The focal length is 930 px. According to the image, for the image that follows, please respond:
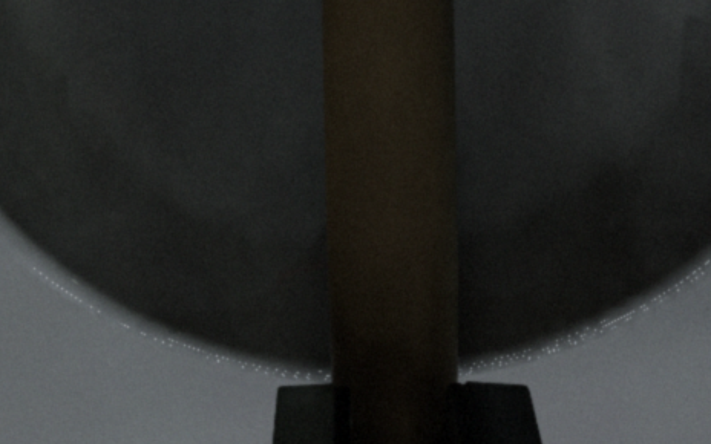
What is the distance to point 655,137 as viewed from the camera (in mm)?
106

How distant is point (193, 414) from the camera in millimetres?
286

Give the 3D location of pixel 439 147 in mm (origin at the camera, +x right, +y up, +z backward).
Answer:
(8, 7, -92)

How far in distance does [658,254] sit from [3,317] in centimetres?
20.1

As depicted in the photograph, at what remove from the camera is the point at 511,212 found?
0.117 meters

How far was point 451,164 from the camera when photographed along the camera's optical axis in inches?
3.66

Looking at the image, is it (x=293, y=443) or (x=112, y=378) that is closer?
(x=293, y=443)

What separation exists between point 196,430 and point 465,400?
230mm

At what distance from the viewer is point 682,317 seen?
0.255 metres

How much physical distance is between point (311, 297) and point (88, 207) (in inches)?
1.12

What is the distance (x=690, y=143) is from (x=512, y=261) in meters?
0.025

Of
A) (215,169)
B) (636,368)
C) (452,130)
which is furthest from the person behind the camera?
(636,368)

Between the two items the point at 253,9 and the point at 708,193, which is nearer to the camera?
the point at 708,193

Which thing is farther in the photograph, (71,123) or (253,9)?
(253,9)

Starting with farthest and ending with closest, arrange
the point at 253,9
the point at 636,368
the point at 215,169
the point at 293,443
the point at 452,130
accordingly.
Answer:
the point at 636,368 > the point at 253,9 > the point at 215,169 > the point at 452,130 > the point at 293,443

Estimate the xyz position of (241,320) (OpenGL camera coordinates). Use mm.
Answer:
(-13, -11, -106)

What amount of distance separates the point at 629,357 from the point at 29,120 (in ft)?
0.692

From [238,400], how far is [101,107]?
184 millimetres

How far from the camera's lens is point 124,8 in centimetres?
12.3

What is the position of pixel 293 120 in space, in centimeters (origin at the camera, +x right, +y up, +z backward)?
(-0.9, 1.5, -13.3)

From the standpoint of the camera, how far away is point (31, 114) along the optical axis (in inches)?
3.81

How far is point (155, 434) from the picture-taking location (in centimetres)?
29.4

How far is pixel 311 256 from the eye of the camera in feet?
0.382
